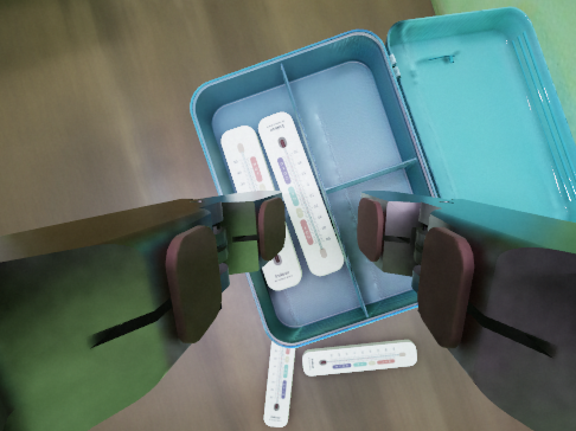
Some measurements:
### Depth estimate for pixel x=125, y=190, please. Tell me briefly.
Pixel x=125, y=190 has a depth from the camera of 0.358 metres.

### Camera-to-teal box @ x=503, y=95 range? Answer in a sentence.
In this image, the depth of the teal box @ x=503, y=95 is roughly 0.232 metres.

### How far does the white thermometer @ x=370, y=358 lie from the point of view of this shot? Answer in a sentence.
The range from the camera to the white thermometer @ x=370, y=358 is 0.286 metres.

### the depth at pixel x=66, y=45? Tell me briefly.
Pixel x=66, y=45 is at a depth of 0.387 metres.

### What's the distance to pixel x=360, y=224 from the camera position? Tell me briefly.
The camera is separated from pixel x=360, y=224 by 0.132 metres.

